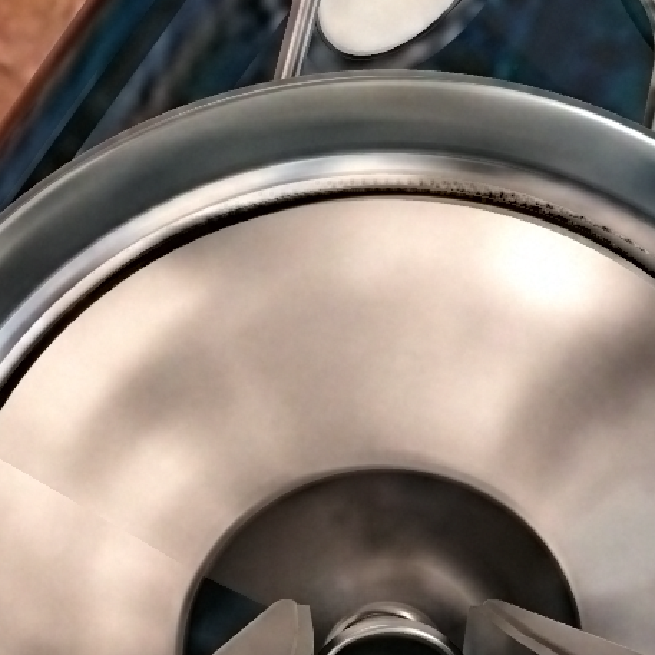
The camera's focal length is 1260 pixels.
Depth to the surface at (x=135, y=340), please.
10.7cm.

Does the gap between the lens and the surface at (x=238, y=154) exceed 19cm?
No.

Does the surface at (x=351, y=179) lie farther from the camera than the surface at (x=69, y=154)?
No.

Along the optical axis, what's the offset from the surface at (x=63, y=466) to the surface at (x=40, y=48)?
8.3cm.

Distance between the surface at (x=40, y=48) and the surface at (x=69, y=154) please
4.7cm.

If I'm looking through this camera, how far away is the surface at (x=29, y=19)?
19.0cm.

